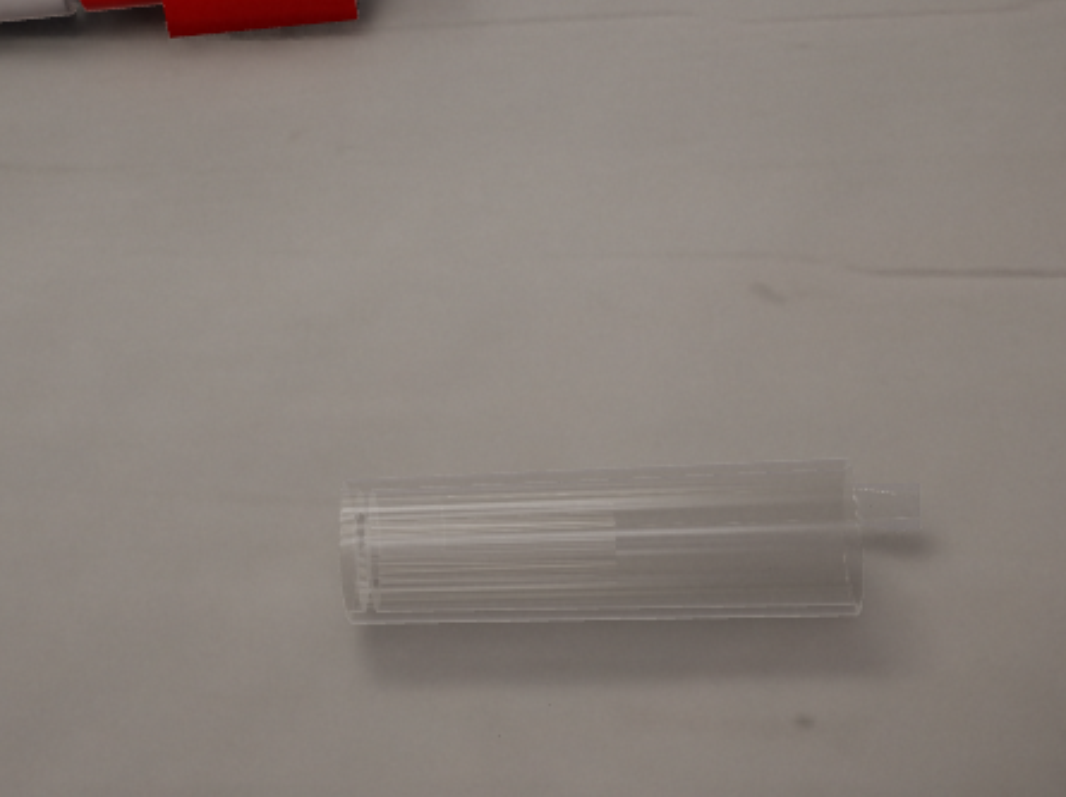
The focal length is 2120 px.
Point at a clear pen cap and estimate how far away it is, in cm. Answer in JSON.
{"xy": [650, 551], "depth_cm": 16.0}
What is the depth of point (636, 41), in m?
0.241
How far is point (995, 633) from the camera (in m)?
0.162
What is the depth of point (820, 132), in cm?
22.1
